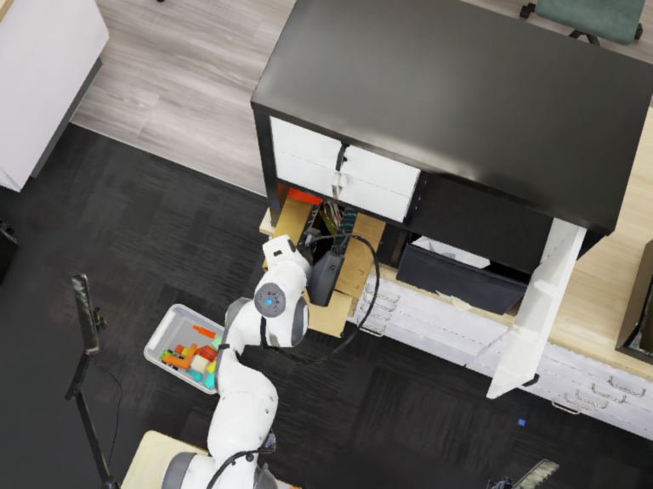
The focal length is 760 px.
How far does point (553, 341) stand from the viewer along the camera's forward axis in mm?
2182

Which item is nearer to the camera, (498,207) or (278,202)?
(498,207)

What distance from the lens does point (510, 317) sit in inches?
86.08

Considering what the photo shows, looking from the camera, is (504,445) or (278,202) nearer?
(278,202)

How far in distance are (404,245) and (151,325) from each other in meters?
1.28

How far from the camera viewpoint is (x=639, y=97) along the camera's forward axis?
5.088 feet

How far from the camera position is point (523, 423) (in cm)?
293.2

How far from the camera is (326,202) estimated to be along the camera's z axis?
207.8cm

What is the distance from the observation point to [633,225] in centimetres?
228.6

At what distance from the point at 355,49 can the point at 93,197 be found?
1.95m

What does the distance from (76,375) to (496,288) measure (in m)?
1.06

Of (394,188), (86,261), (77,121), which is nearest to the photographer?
(394,188)

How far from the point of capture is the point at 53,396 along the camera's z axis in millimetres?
2936

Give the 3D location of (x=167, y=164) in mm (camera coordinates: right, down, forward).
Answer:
(-687, -346, 3260)

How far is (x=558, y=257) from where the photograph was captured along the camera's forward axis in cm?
158.5

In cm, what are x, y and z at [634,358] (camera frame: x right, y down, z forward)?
(87.8, 32.6, 215.6)

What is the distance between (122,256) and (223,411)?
1870mm
